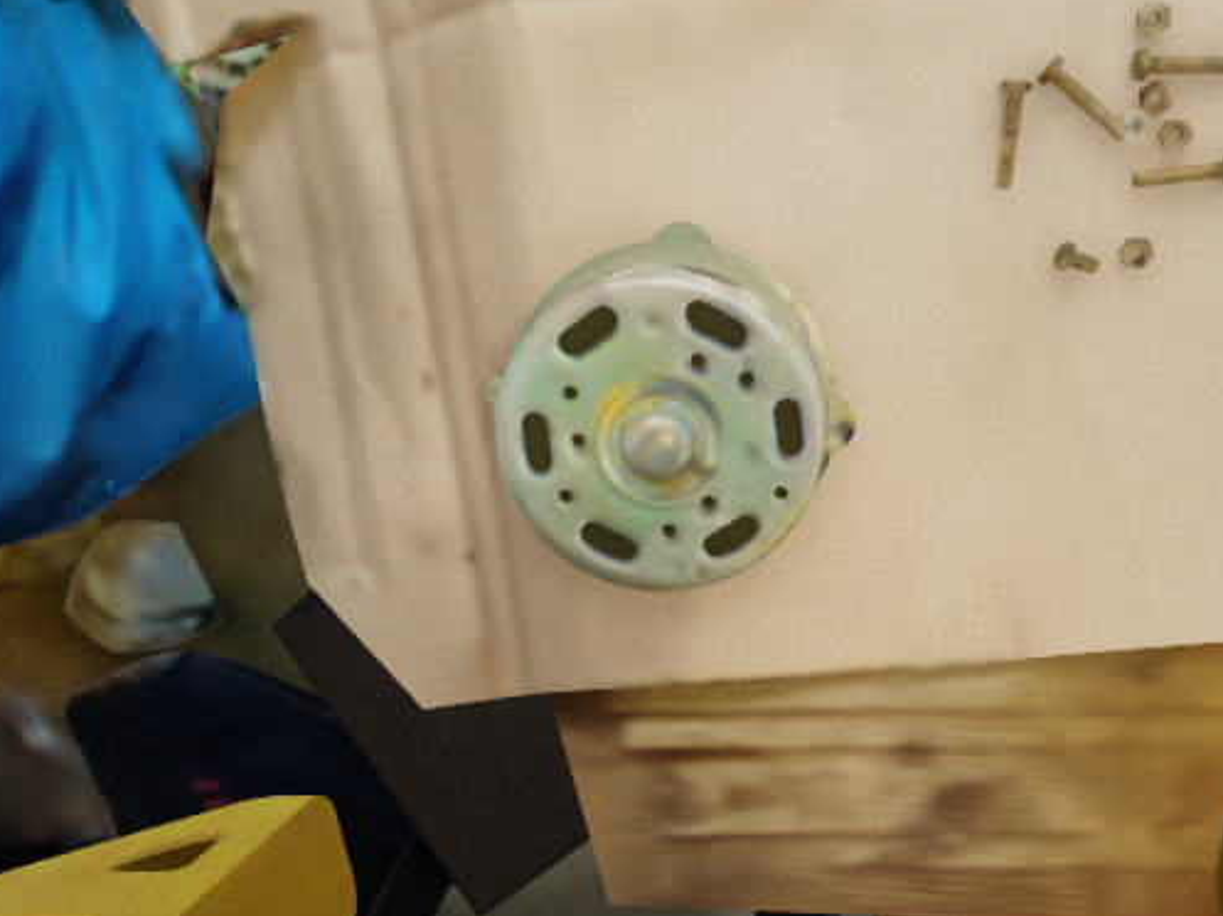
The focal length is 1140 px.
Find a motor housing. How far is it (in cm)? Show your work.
Location: (623, 405)
Endpoints: (568, 561), (763, 268)
Apparent size = √((763 − 568)² + (561 − 268)²) = 352 px
Physical size ≈ 8.4 cm
Distance = focal length × physical size / apparent size = 1140 × 8.4 / 352 = 27.2 cm
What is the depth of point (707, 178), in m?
0.269
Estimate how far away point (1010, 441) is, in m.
0.288
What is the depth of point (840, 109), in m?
0.263
